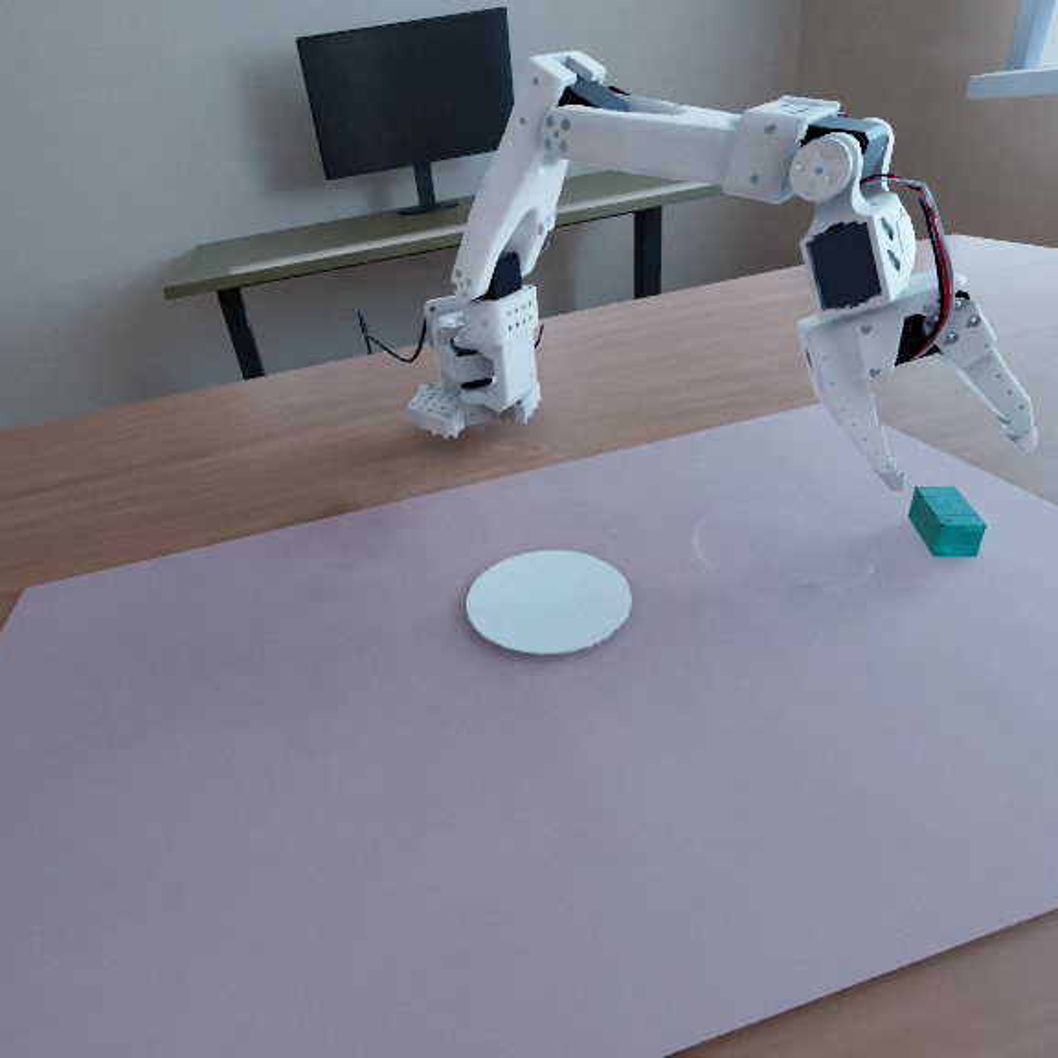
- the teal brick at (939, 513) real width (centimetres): 3.7
